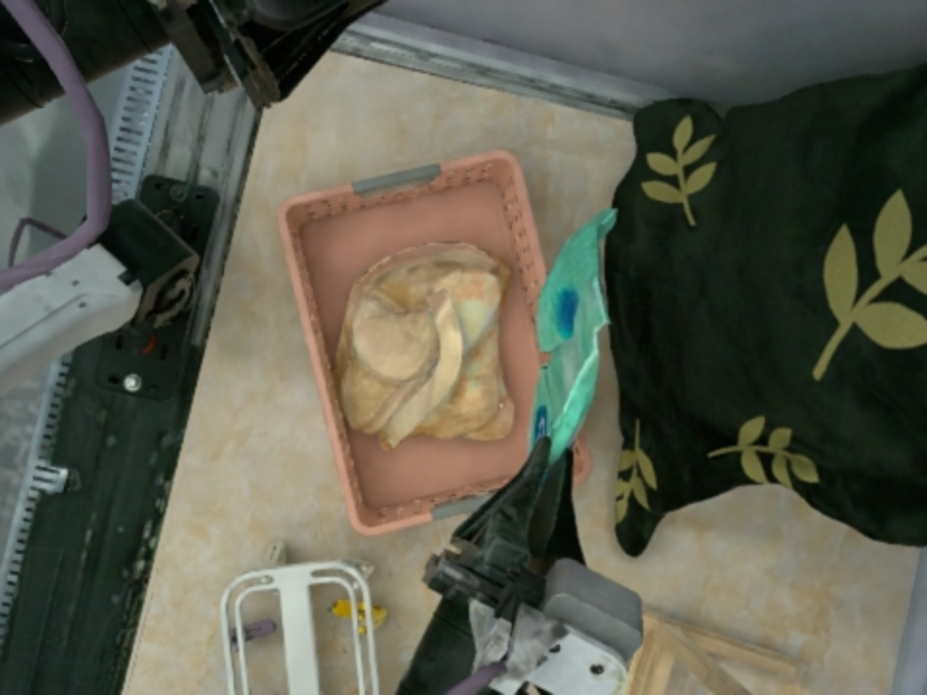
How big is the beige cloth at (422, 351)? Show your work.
Physical span ~ 17.1 cm
Opposite edges: (421, 245), (424, 434)
Apparent span = sqrt((424 - 421)**2 + (434 - 245)**2) = 189 px
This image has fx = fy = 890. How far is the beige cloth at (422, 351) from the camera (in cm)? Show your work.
Distance from the camera = focal length * physical span / apparent span = 890 * 17.1 / 189 = 80.5 cm
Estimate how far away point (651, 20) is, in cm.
75.2
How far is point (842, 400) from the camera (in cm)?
66.1
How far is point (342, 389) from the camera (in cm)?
79.3
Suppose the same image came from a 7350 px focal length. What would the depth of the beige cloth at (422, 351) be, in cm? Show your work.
Distance from the camera = focal length * physical span / apparent span = 7350 * 17.1 / 189 = 665.0 cm
